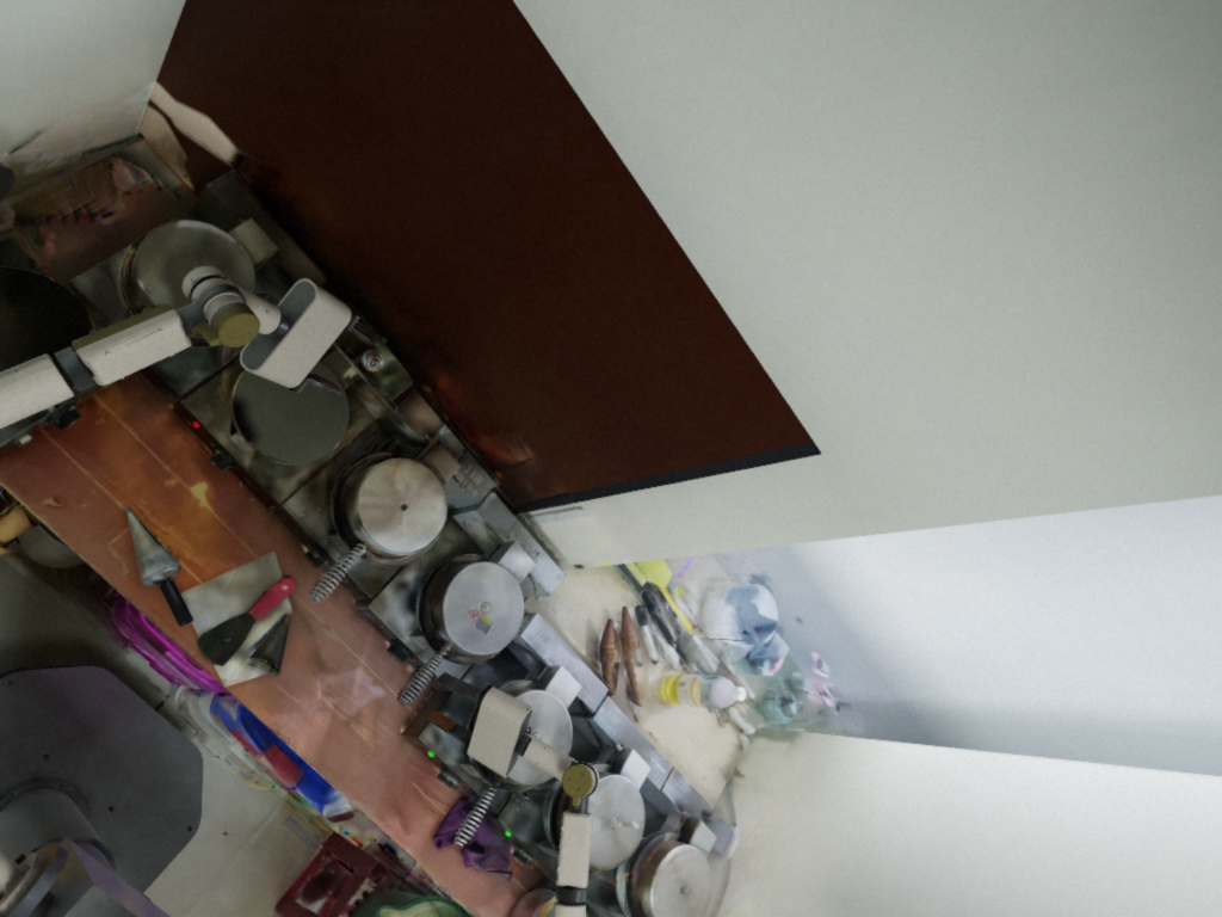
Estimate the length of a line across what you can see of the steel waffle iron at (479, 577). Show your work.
True size ≈ 37.2 cm
Edge pixels: (390, 656), (530, 533)
Apparent size = sqrt((530 - 390)^2 + (656 - 533)^2) = 186 px
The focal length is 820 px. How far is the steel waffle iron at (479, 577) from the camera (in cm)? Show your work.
Depth = focal length * true size / apparent size = 820 * 37.2 / 186 = 164.0 cm
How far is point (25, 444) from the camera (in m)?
1.36
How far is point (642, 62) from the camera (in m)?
0.93
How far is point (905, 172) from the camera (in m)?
0.85
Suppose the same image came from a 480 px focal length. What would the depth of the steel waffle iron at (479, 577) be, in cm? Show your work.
Depth = focal length * true size / apparent size = 480 * 37.2 / 186 = 96.0 cm
